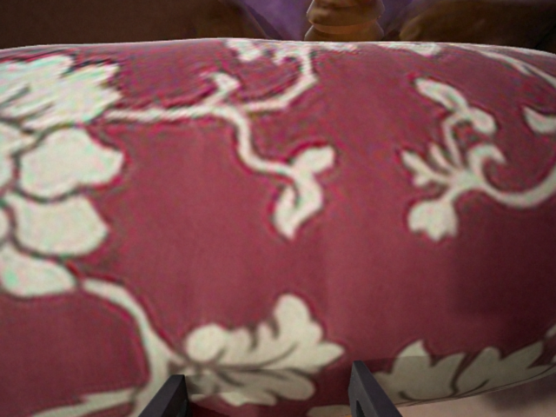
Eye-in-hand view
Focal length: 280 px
Of the spot at (418, 33) and the spot at (460, 45), which lies nearer to the camera?

Should be the spot at (460, 45).

What's the distance from my viewpoint to the spot at (169, 209)?

Its depth is about 3.7 inches.

I'd like the distance from the camera to the spot at (7, 105).

4.1 inches or so.

How far does the camera sit from the spot at (414, 307)?

4.1 inches from the camera.

Tell me how far it is between the spot at (7, 105) and the spot at (531, 193).

approx 7.8 inches

